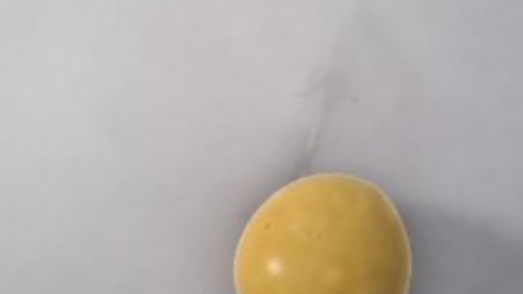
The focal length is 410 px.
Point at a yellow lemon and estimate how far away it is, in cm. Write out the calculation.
Position in the image: (302, 289)
Edge pixels: (239, 240), (407, 293)
Span in pixels = √((407 - 239)² + (293 - 240)²) = 176 px
Real span ≈ 5.6 cm
Distance from the camera = focal length · real span / span in pixels = 410 · 5.6 / 176 = 13.0 cm
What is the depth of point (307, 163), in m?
0.187
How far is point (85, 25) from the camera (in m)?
0.201
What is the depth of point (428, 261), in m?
0.178
